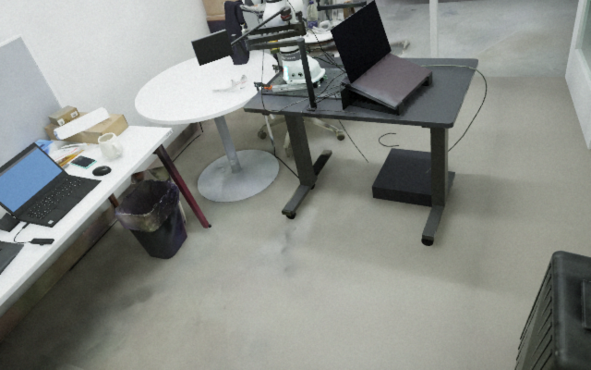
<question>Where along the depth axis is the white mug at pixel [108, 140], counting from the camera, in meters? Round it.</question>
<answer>Maybe 2.2 m.</answer>
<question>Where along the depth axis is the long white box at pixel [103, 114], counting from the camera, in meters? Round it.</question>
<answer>Maybe 2.5 m.</answer>
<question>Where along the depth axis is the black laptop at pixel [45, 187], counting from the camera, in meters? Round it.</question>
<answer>Maybe 2.2 m.</answer>
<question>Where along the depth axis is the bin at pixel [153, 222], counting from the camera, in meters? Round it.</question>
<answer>Maybe 2.5 m.</answer>
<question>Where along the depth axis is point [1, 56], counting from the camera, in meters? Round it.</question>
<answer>Maybe 2.3 m.</answer>
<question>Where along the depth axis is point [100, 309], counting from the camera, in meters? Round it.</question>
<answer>Maybe 2.5 m.</answer>
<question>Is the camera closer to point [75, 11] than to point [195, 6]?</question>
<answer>Yes</answer>
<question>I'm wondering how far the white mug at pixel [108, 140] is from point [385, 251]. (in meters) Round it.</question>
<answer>Roughly 1.5 m.</answer>
